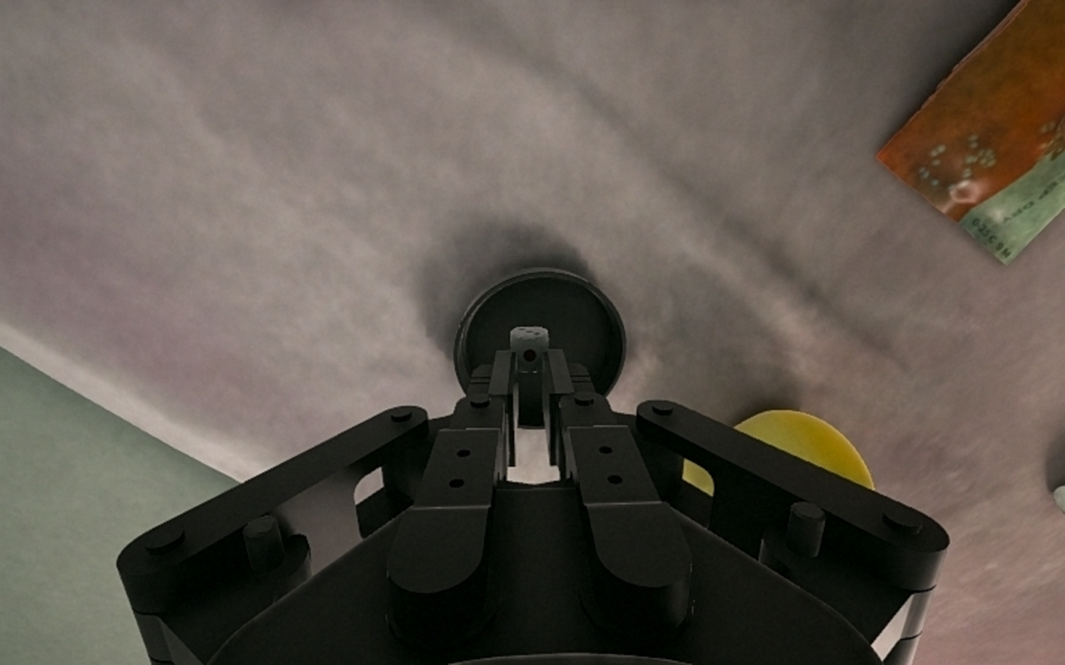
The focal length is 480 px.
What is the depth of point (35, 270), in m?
0.198
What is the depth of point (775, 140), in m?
0.213
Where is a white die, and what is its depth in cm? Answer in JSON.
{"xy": [527, 342], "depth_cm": 15.3}
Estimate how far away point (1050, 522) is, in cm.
34.3
